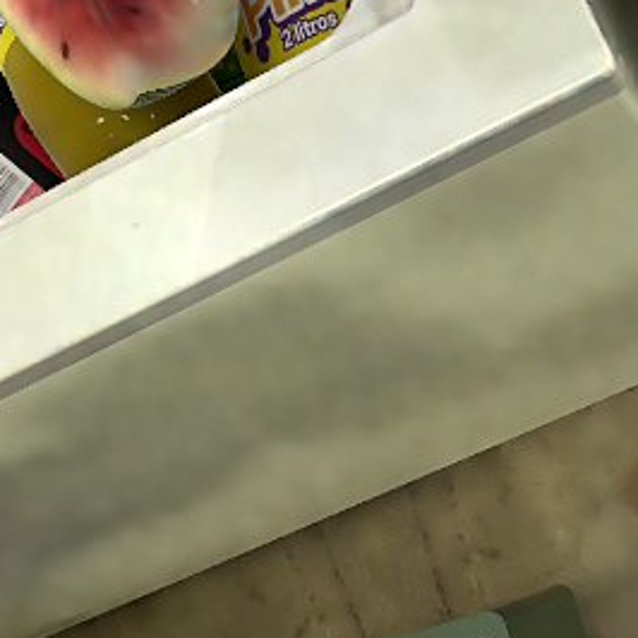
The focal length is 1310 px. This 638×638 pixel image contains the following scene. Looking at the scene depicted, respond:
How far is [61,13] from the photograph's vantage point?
0.61m

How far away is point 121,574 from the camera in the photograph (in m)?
0.99

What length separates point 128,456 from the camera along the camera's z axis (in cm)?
59.6

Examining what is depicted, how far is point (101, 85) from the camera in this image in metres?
0.62

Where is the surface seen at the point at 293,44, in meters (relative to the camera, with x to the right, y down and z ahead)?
(-0.013, -0.142, 0.669)

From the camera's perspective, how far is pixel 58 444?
52.6 centimetres

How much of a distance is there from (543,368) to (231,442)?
0.22 metres

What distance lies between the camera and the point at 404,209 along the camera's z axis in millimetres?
394

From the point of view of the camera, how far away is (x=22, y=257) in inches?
16.14

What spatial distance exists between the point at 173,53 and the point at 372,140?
0.28 m

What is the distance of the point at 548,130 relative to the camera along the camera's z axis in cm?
37.1

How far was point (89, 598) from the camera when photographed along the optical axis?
106.4 cm

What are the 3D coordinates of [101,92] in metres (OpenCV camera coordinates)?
(-0.104, -0.109, 0.625)

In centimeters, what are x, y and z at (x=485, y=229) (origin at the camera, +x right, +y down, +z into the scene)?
(5.7, -3.1, 44.6)
